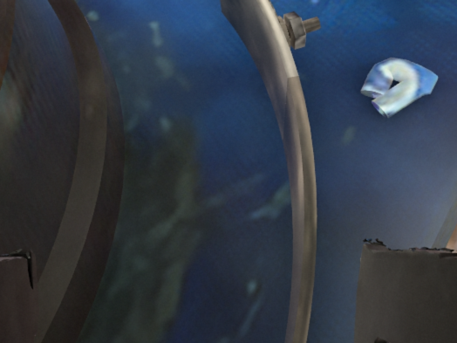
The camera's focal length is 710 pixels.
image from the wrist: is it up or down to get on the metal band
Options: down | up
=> up
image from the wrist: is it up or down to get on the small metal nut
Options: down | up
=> up
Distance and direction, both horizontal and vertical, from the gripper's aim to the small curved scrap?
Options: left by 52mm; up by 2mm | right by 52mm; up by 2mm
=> right by 52mm; up by 2mm
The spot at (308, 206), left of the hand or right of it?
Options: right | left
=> right
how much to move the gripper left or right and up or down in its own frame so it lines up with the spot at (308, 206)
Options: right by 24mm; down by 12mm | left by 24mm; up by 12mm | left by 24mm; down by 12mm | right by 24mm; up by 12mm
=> right by 24mm; down by 12mm
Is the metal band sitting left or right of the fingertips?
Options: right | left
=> right
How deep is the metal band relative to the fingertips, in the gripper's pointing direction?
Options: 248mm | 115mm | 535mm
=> 115mm
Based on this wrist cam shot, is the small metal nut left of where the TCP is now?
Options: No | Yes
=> No
